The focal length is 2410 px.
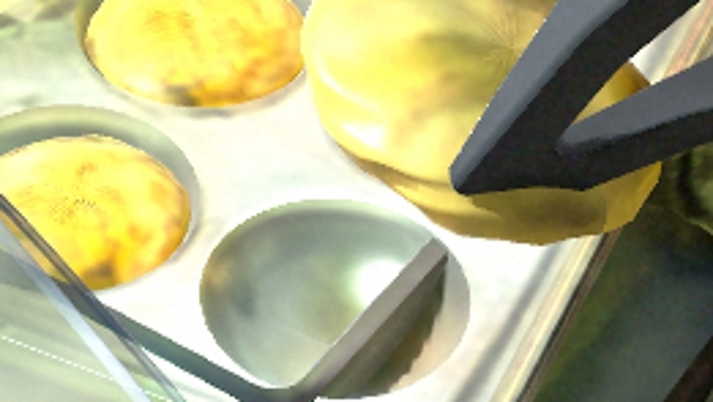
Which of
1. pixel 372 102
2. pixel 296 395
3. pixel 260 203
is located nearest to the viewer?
pixel 372 102

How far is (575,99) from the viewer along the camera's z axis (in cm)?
33.9

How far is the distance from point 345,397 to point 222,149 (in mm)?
77

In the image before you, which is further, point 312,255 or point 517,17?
point 312,255

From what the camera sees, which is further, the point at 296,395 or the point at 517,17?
the point at 296,395

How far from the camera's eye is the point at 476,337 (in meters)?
0.57

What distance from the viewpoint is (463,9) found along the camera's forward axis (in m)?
0.37

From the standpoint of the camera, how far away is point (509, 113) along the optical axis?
340 millimetres

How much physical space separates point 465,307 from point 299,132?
0.07m

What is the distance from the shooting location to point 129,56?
626 millimetres

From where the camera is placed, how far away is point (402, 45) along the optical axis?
0.36m

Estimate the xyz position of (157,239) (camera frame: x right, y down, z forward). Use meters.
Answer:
(-0.048, 0.009, 0.581)

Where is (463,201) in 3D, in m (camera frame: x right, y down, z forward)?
(0.015, 0.000, 0.350)

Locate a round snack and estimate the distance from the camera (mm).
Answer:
(413,94), 355 mm

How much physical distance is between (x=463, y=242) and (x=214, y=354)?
0.07 m

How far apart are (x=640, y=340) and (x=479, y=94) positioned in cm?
28.2

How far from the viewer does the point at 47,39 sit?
62.9 cm

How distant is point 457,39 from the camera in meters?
0.36
